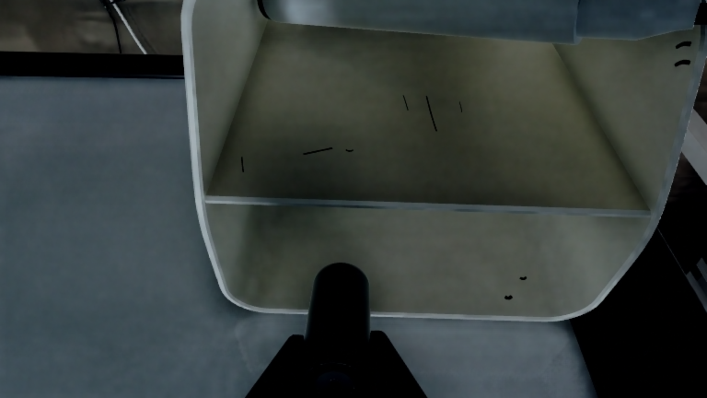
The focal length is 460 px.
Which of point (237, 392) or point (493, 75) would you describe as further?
point (493, 75)

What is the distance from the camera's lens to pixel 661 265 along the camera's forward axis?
0.520 ft

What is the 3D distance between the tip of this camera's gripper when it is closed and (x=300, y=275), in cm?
5.4

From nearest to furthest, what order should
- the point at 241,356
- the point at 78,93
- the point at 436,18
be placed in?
the point at 436,18
the point at 241,356
the point at 78,93

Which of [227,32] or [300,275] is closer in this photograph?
[227,32]

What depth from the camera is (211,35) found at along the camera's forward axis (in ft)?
0.381

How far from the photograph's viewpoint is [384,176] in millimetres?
125

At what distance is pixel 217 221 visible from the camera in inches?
5.10

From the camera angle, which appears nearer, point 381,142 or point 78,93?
point 381,142

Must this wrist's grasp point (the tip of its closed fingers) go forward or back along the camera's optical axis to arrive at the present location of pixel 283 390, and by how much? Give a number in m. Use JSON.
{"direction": "back", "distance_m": 0.029}

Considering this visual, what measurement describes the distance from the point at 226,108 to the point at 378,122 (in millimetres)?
45

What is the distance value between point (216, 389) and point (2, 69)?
21.7cm

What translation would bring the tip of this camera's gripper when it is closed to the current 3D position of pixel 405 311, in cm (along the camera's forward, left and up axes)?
(4.2, -2.1, 0.0)

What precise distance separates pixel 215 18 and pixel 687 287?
0.168 meters

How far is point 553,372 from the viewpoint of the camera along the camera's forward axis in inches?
5.67

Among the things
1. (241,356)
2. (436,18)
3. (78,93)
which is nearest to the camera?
(436,18)

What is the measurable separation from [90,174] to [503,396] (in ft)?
0.595

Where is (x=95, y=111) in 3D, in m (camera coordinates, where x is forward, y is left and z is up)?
(0.226, 0.127, 0.043)

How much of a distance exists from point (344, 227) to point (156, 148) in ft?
0.320

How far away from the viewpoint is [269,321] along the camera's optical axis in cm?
15.3

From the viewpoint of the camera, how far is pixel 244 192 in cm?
11.9

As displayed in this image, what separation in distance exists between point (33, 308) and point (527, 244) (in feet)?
0.572

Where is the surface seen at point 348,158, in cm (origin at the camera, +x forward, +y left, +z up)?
(12.9, 0.1, 1.1)

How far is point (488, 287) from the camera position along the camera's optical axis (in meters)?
0.160

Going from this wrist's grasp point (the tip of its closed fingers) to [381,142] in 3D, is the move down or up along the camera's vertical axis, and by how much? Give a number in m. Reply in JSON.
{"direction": "up", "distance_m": 0.054}

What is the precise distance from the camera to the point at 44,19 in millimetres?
1086

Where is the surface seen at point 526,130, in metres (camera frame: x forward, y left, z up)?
(0.140, -0.053, 0.021)
